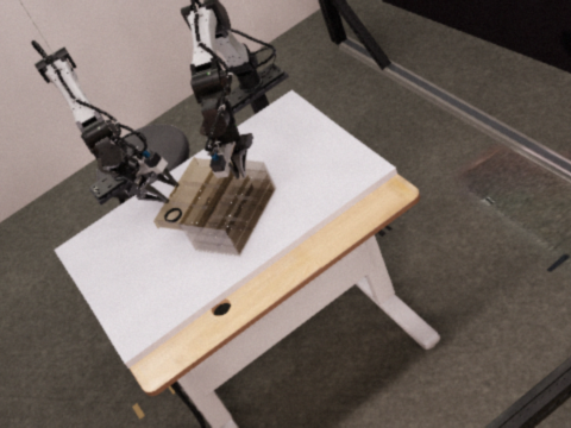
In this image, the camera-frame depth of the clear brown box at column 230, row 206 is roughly 1.97 meters.
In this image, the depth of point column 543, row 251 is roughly 2.51 meters.
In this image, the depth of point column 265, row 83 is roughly 2.41 meters.
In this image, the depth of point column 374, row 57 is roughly 3.32 meters.
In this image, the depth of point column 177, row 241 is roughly 2.10 meters.
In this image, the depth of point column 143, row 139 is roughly 2.28 meters.
